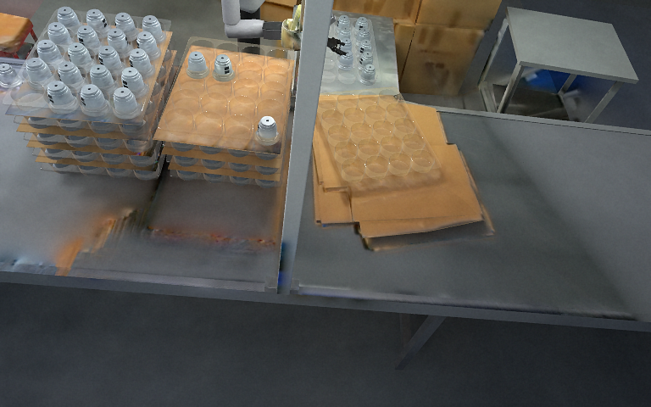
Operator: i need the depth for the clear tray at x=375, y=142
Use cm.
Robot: The distance between the camera and the clear tray at x=375, y=142 comes out to 206 cm.
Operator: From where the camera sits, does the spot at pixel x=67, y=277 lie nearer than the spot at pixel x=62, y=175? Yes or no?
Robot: Yes
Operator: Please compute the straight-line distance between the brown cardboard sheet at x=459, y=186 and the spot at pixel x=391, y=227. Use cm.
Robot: The brown cardboard sheet at x=459, y=186 and the spot at pixel x=391, y=227 sit about 40 cm from each other.
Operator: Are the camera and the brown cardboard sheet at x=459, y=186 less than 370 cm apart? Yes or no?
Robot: Yes
